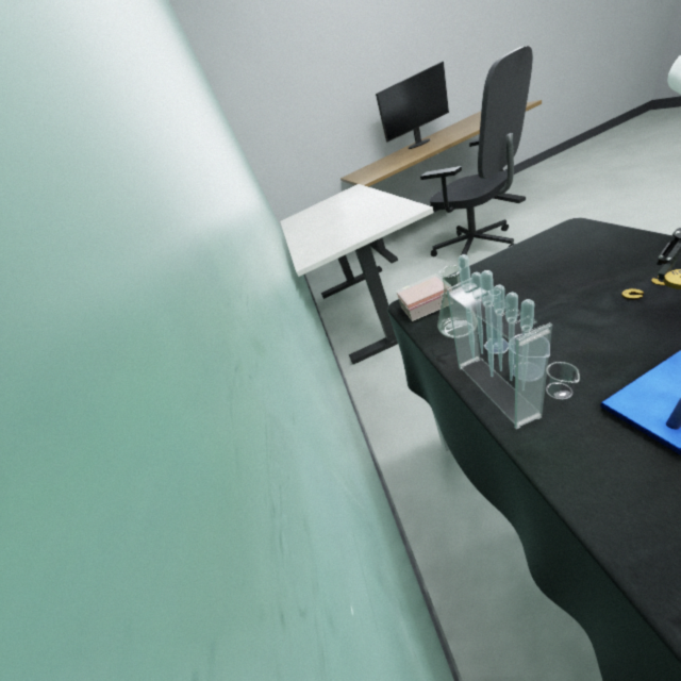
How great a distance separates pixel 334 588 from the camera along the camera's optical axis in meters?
0.277

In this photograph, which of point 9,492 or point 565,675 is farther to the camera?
point 565,675

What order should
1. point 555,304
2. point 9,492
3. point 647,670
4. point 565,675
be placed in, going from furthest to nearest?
point 565,675
point 555,304
point 647,670
point 9,492

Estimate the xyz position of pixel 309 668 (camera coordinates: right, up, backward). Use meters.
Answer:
(-0.021, -0.217, -0.186)

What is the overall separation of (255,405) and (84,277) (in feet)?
0.594

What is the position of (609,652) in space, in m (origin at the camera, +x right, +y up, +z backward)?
(0.350, -0.407, -0.367)

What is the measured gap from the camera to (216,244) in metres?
0.419

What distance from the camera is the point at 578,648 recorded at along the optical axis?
0.711 m

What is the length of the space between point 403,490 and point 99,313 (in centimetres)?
122.3

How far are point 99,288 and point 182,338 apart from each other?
6.6 cm

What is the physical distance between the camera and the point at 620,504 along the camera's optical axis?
0.326 m

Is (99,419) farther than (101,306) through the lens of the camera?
No

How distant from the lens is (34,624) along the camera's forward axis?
3.15 inches

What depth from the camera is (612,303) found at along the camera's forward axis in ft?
1.753

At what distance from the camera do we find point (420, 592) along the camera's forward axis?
0.820m

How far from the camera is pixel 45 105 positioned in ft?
0.609

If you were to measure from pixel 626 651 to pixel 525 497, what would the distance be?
165 millimetres

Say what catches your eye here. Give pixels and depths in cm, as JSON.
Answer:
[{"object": "small glass beaker", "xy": [555, 385], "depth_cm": 42.5}, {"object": "clear pipette stand", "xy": [537, 347], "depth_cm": 33.4}]
